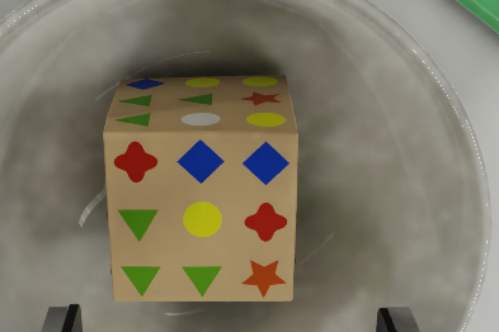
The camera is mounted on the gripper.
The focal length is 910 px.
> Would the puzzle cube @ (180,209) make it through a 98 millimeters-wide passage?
Yep.
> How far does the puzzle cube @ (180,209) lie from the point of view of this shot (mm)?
257 millimeters.
